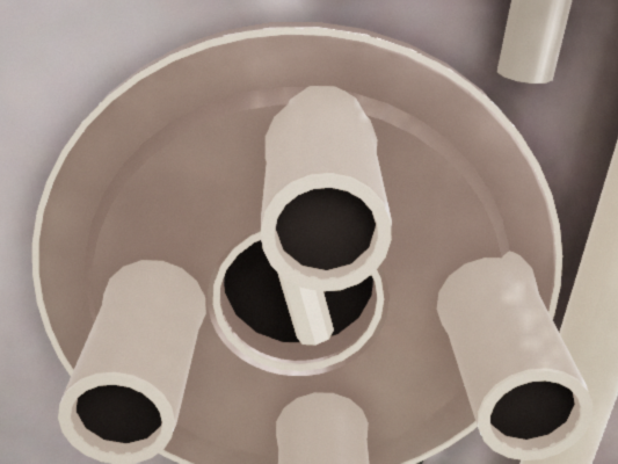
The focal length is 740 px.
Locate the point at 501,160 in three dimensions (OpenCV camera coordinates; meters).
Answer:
(0.032, -0.012, 0.122)

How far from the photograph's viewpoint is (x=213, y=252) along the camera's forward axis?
126mm

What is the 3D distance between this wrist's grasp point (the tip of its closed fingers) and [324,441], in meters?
0.033

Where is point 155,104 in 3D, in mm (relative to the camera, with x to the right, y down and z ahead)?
(-24, -20, 118)

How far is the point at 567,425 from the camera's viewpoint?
0.350 ft

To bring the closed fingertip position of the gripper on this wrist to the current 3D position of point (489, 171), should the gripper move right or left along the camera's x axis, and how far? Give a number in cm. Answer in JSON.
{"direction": "right", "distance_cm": 2.9}

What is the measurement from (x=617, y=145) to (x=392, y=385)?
0.058 metres

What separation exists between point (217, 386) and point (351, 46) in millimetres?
67

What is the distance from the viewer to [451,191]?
0.398ft

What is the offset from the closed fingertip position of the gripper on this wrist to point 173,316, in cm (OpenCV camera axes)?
(-2.3, -1.6, 2.0)

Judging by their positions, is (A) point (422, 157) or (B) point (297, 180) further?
(A) point (422, 157)

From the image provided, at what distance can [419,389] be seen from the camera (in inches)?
5.49

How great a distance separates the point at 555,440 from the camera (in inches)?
4.21

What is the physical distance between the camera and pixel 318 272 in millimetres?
95

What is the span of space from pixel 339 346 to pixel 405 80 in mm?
52

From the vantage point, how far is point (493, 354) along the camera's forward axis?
0.107 meters

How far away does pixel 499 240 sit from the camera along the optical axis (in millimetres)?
126

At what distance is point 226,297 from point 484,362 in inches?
2.06

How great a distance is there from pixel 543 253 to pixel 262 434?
6.3 cm

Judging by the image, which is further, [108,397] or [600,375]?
[600,375]

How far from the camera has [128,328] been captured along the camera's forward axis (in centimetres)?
11.0

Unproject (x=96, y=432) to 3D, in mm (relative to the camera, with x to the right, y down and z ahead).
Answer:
(-31, 29, 108)

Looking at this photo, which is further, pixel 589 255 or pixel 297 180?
pixel 589 255

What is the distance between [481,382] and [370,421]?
0.140 ft
